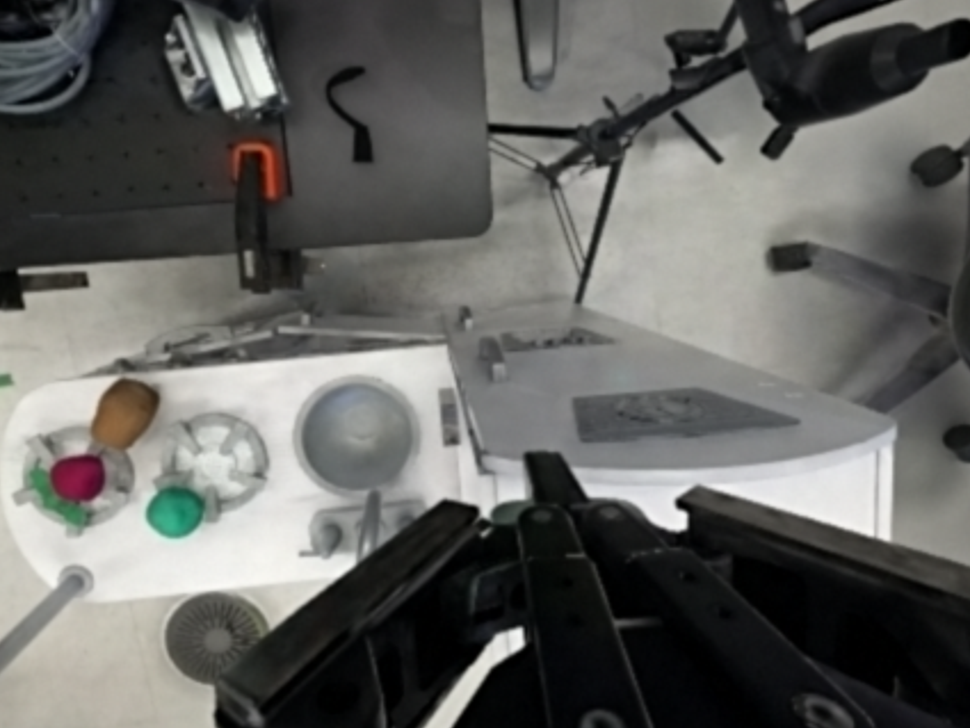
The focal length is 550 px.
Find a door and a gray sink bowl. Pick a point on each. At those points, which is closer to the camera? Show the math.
Door: pixel (610, 425), depth ~ 34.8 cm
Gray sink bowl: pixel (350, 414), depth ~ 77.2 cm
Compare the depths: 34.8 < 77.2
Answer: door
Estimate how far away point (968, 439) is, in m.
1.205
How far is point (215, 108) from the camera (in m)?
0.403
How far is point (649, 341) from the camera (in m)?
0.628
